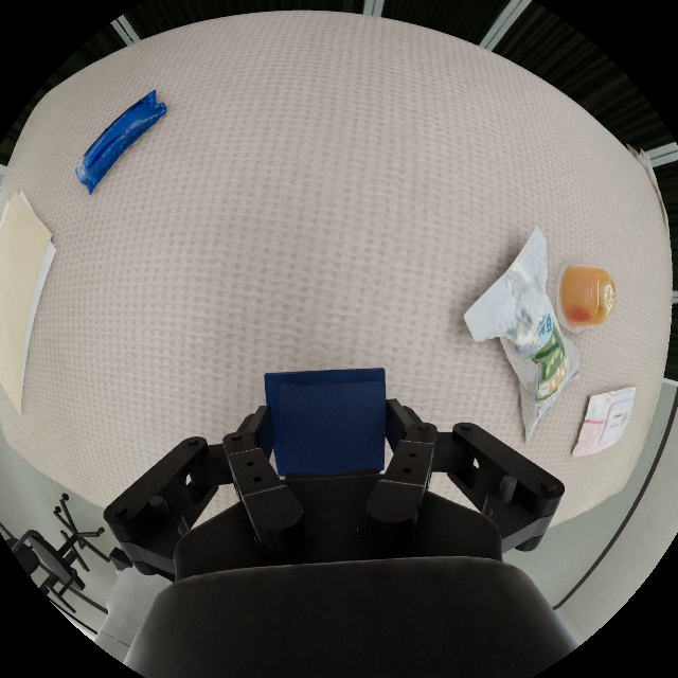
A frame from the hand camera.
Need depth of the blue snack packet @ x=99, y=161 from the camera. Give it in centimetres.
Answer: 15.6 cm.
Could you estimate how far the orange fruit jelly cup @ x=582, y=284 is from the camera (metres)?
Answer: 0.191 m.
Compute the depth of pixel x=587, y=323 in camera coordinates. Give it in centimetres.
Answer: 20.0 cm.
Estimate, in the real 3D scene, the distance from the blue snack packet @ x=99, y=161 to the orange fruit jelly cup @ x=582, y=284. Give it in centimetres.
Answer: 51.9 cm.
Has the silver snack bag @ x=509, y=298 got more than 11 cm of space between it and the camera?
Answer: Yes.
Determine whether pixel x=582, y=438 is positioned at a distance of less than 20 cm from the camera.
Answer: No.
